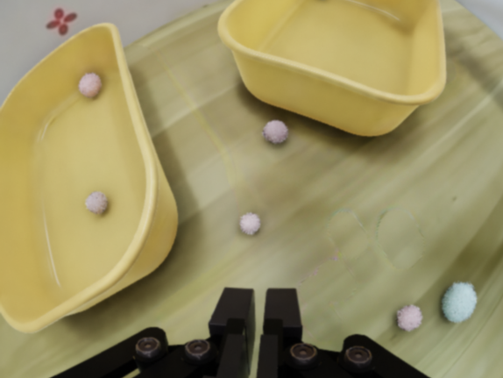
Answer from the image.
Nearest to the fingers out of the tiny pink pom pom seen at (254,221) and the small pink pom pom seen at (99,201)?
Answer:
the tiny pink pom pom
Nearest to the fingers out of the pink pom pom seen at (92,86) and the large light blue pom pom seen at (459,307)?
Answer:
the large light blue pom pom
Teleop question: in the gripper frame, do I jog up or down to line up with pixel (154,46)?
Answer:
up
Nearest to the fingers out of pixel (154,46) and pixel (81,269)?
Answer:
pixel (81,269)
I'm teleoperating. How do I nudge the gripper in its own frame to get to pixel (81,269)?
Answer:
15.3 cm left, 3.8 cm down, 7.4 cm forward
